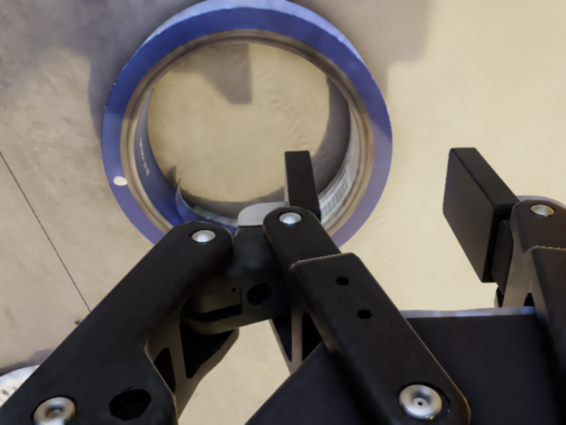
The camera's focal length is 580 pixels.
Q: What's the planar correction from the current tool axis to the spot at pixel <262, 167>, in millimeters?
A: left 34; down 18
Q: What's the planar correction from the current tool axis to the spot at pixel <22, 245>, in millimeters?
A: left 131; down 51
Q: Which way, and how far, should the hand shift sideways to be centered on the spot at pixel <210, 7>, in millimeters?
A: left 48
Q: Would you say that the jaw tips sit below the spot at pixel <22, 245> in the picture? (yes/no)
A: no
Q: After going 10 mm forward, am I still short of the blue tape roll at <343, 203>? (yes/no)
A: yes
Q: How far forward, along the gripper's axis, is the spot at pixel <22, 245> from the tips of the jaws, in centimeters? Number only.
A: 5
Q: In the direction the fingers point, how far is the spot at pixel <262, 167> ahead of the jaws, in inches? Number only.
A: 2
